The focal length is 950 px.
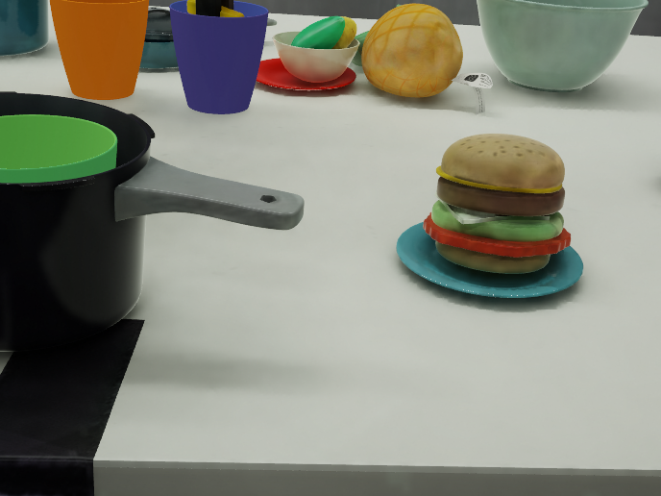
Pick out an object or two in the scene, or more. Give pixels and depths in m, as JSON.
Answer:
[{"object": "black saucepan", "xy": [79, 266], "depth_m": 0.402}, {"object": "large pale green bowl", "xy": [550, 54], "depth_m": 0.861}, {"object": "toy hamburger", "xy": [511, 165], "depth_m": 0.485}, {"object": "blue cup", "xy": [206, 44], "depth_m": 0.731}, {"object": "orange cup", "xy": [109, 65], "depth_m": 0.766}]

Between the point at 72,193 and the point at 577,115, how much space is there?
560mm

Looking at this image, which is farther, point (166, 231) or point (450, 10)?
point (450, 10)

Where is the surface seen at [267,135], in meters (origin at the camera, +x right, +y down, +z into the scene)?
(-0.048, -0.086, 0.725)

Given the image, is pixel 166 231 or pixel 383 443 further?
pixel 166 231

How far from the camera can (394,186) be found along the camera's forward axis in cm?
63.8

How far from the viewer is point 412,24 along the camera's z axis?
81.2 cm

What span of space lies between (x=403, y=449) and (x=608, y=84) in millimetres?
684

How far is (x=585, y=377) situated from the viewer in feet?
1.388

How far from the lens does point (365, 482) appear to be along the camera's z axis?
360 mm

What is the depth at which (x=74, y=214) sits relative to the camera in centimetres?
39.0

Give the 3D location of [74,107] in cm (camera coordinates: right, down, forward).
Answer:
(-12.6, -6.9, 47.2)

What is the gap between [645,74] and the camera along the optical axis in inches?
39.60

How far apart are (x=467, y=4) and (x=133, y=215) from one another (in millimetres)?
1080

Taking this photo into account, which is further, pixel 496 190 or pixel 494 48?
pixel 494 48

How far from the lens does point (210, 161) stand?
661mm

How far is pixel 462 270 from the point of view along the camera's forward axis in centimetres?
51.5

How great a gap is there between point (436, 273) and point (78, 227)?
0.633ft
